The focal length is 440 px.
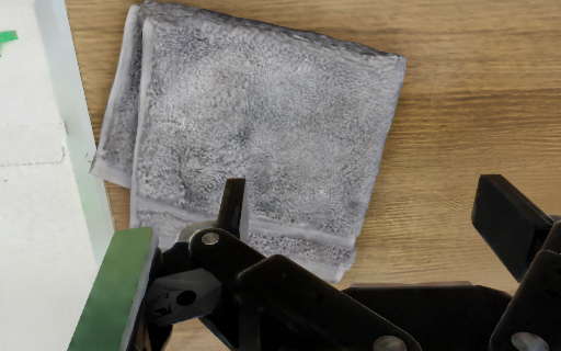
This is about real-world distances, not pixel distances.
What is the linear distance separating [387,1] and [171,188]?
7.47 inches

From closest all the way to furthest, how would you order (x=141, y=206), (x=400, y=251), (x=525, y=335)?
(x=525, y=335)
(x=141, y=206)
(x=400, y=251)

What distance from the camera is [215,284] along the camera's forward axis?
0.385ft

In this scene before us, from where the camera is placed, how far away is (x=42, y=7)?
911mm

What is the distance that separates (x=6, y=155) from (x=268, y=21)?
984 millimetres

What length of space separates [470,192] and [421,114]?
0.080 meters

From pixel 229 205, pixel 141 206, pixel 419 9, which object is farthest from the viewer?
pixel 141 206

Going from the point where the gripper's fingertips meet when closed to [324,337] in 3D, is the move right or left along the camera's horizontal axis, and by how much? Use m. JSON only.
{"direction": "left", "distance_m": 0.021}

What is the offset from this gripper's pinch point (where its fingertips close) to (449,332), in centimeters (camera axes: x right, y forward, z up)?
(0.5, -8.7, -2.9)

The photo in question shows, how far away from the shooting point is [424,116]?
0.315m

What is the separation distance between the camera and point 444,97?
310mm

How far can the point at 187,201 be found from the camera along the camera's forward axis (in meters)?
0.304

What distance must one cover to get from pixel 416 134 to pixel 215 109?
14.9cm

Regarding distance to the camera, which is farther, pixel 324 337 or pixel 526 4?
pixel 526 4

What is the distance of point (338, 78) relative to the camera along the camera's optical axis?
0.273 metres

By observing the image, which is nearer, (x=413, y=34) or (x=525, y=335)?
(x=525, y=335)

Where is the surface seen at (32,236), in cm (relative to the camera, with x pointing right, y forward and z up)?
(-63.5, 111.5, -15.6)

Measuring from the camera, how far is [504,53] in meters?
0.301

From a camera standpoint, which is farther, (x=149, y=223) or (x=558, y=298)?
(x=149, y=223)

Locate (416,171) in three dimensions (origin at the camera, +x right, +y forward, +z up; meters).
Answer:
(0.104, 0.332, 0.003)

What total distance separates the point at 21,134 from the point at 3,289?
0.452m

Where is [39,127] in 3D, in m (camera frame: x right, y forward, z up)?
(-0.557, 1.009, 0.110)

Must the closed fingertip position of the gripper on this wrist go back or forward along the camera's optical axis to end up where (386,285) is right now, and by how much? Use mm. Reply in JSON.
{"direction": "back", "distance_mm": 72}

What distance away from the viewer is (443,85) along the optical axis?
307 millimetres

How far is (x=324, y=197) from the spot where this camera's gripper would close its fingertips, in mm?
135

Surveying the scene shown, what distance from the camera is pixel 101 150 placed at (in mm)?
303

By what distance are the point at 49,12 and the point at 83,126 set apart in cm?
25.0
